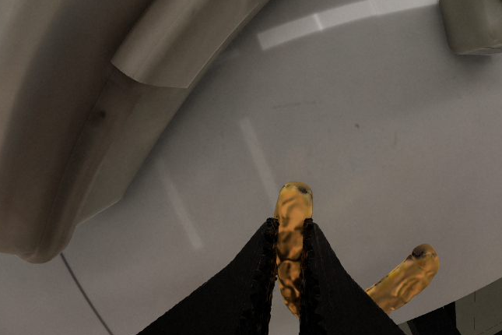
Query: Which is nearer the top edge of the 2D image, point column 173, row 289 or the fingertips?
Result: The fingertips.
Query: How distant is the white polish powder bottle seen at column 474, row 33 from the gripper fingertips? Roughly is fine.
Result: Approximately 0.14 m.
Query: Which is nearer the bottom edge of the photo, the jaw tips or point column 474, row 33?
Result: The jaw tips.
